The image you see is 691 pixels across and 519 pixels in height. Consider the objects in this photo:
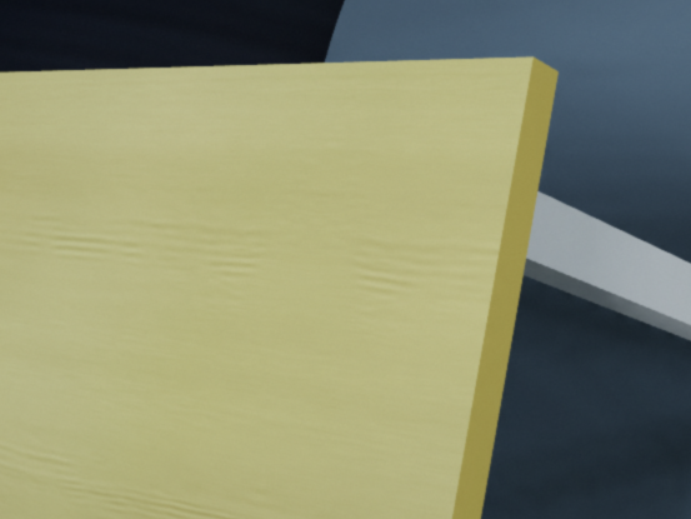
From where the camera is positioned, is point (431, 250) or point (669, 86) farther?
point (669, 86)

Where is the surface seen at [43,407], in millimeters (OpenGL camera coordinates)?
(-193, -94, -973)

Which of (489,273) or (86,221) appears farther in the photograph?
(86,221)

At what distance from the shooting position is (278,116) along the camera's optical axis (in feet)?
2.946

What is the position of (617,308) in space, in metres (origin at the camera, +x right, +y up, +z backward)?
(0.182, -0.033, -1.031)

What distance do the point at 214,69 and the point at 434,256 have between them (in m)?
0.220

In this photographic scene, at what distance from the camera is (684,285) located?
103.6 centimetres

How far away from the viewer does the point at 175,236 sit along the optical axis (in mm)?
930

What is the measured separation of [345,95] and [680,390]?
75.9 centimetres

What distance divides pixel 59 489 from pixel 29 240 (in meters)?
0.175

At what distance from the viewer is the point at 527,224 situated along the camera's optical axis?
2.615ft

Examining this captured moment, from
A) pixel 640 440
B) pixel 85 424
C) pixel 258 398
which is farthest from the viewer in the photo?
pixel 640 440

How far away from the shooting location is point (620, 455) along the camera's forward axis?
1.540 meters

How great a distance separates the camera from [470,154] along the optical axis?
804 mm

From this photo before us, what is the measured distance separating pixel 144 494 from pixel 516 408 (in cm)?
78.8

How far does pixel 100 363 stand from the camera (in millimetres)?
948

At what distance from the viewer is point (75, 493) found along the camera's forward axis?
3.072ft

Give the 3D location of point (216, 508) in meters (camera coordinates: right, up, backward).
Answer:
(-0.073, -0.140, -0.861)

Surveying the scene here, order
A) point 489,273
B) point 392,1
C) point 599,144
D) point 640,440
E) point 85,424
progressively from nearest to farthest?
point 489,273 < point 85,424 < point 640,440 < point 599,144 < point 392,1

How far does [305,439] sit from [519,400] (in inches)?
32.46

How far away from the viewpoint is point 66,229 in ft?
3.269

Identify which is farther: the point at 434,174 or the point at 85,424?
the point at 85,424
